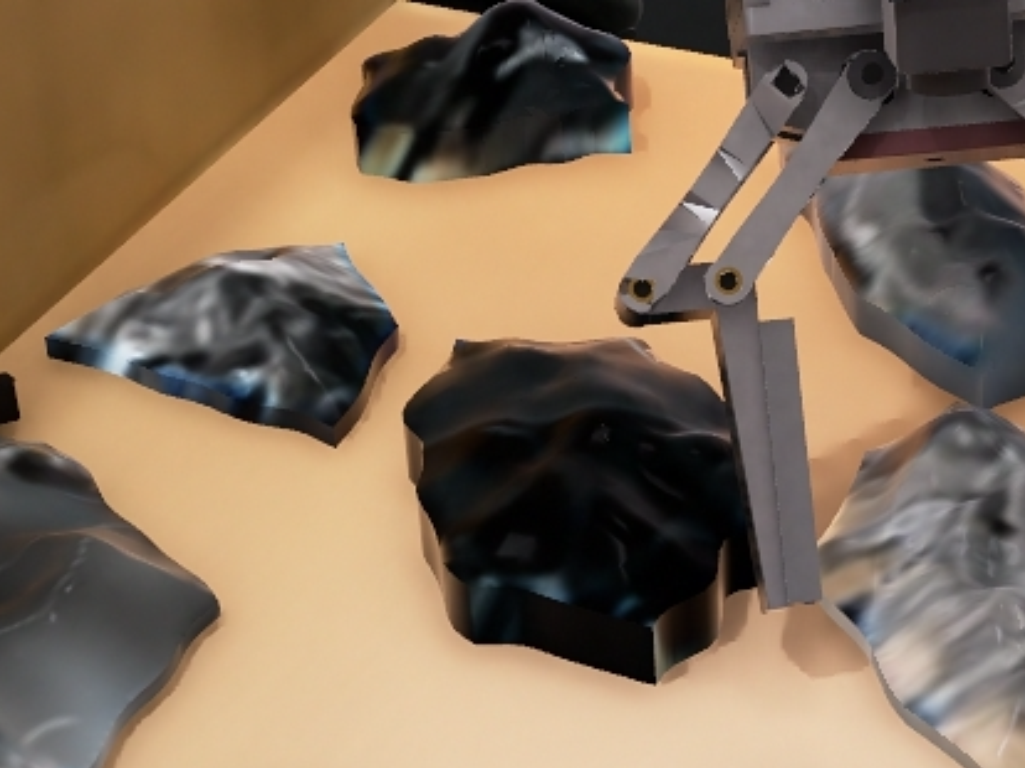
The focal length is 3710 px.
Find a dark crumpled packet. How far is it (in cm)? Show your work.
Position in the image: (424, 125)
Endpoints: (352, 111), (633, 66)
Span in the image = sqrt((633 - 352)**2 + (111 - 66)**2) = 285 px
Real span ~ 7.8 cm
Depth = focal length * real span / span in the image = 3710 * 7.8 / 285 = 101.5 cm
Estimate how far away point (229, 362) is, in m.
0.902
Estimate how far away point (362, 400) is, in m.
0.898
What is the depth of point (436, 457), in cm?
85.1
